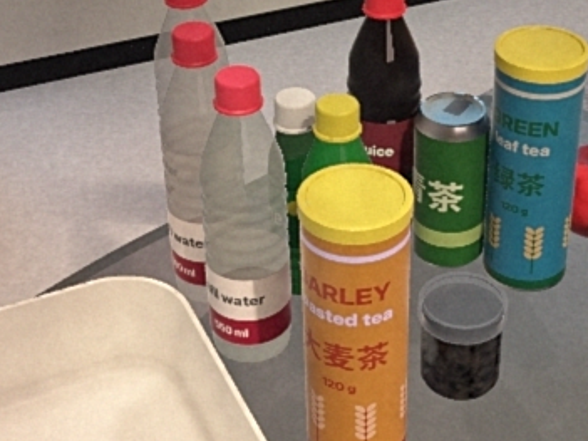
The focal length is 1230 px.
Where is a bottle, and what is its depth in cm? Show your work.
Pixel: (250, 145)
Endpoints: (204, 238), (288, 234)
Size in pixels = √((288 - 204)² + (238 - 234)²) = 84 px
Actual size ≈ 5.7 cm
Distance from the camera = focal length · actual size / size in pixels = 1230 · 5.7 / 84 = 83.5 cm
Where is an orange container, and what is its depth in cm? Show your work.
Pixel: (344, 373)
Endpoints: (305, 348), (406, 348)
Size in pixels = 406 - 305 = 101 px
Actual size ≈ 6.3 cm
Distance from the camera = focal length · actual size / size in pixels = 1230 · 6.3 / 101 = 76.7 cm
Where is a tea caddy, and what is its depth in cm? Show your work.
Pixel: (545, 176)
Endpoints: (529, 291), (543, 25)
Size in pixels = √((543 - 529)² + (291 - 25)²) = 266 px
Actual size ≈ 20.7 cm
Distance from the camera = focal length · actual size / size in pixels = 1230 · 20.7 / 266 = 95.7 cm
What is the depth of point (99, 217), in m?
1.70
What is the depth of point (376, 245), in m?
0.70
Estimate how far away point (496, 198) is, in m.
0.92
